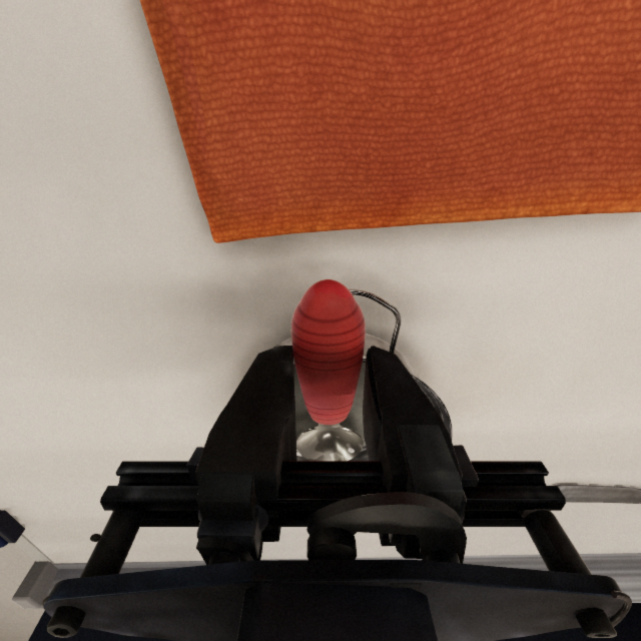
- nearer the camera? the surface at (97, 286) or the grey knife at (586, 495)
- The surface at (97, 286).
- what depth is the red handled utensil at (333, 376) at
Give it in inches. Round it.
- 4 in.
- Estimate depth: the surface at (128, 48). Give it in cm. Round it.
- 10 cm.
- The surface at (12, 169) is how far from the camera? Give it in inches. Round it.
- 5 in.
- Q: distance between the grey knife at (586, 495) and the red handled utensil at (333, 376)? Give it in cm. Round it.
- 22 cm.
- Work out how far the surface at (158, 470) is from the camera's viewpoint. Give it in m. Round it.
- 0.08 m.
